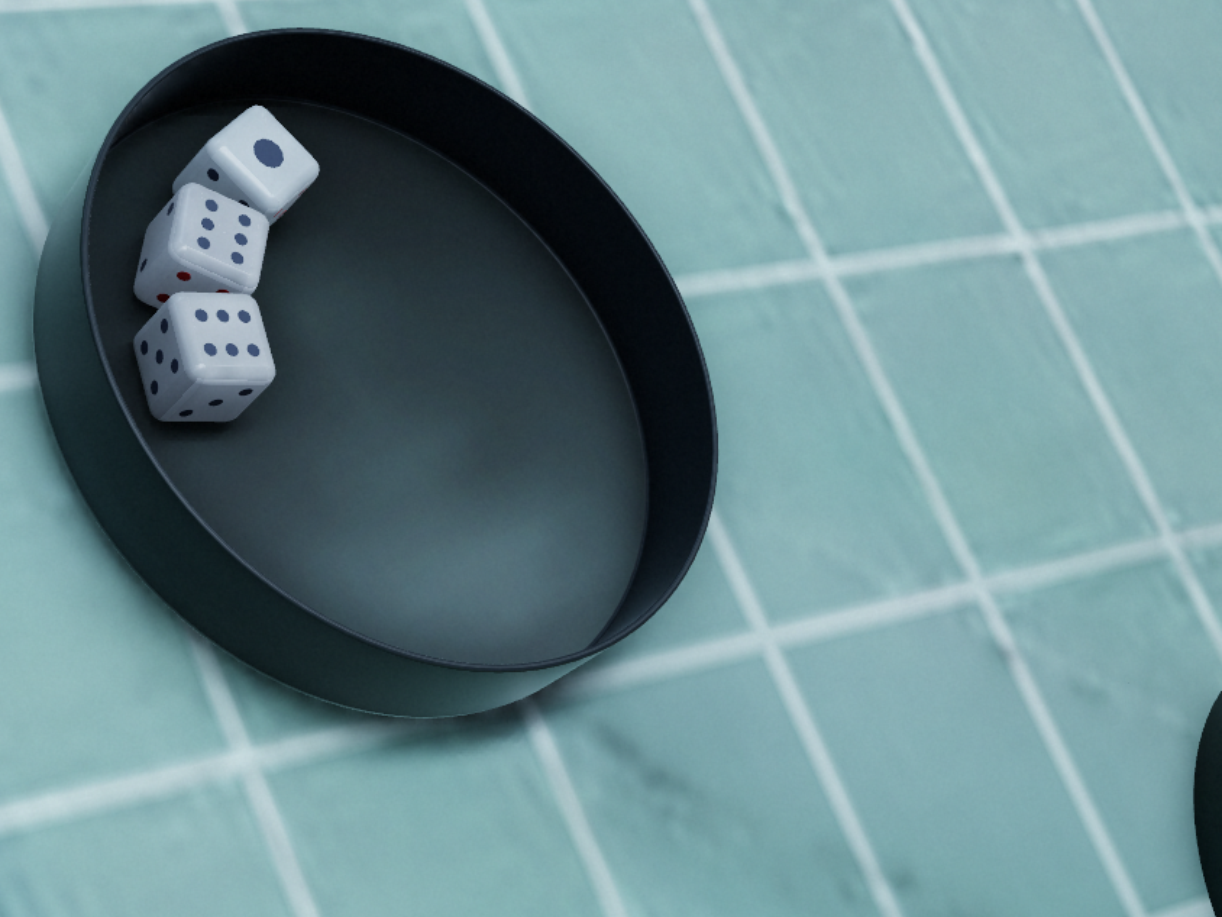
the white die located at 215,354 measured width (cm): 1.5
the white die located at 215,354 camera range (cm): 35.5
